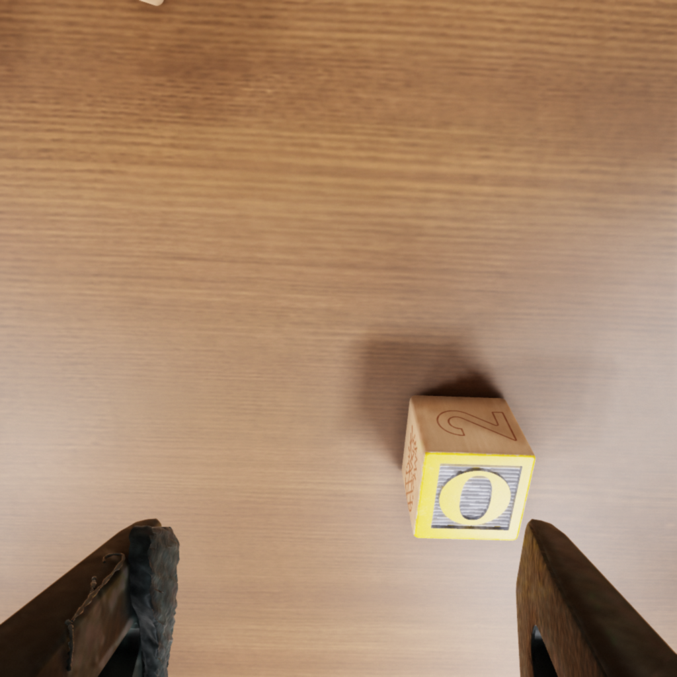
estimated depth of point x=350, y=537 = 0.209 metres
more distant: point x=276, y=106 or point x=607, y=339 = Point x=607, y=339
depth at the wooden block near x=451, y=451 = 0.159 metres
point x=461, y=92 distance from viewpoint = 0.150 metres
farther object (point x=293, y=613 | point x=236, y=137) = Point x=293, y=613
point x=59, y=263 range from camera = 0.167 metres
